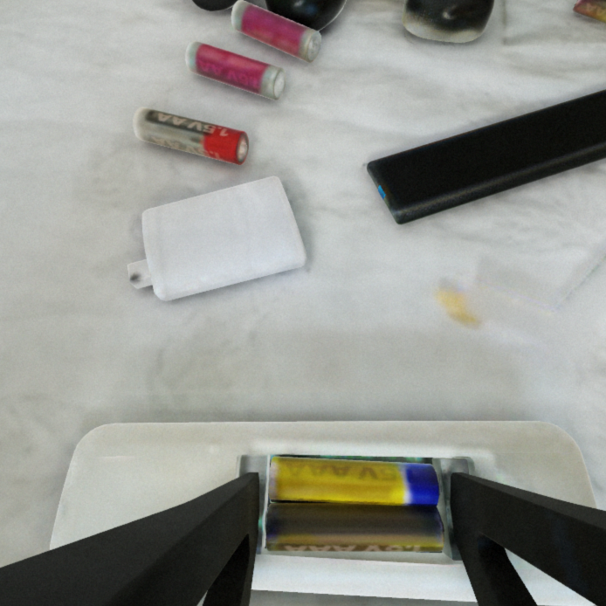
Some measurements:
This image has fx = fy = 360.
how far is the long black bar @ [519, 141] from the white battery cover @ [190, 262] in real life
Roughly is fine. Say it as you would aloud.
fifteen centimetres

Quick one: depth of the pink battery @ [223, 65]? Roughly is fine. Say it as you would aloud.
seventeen centimetres

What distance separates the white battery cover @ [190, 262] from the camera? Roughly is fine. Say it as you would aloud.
thirteen centimetres

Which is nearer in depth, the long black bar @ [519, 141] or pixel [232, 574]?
pixel [232, 574]

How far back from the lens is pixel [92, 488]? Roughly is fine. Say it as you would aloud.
nine centimetres

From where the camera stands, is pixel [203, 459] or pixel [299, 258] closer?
pixel [203, 459]

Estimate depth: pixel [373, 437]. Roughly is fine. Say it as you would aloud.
nine centimetres

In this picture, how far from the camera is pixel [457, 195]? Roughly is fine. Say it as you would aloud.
fourteen centimetres

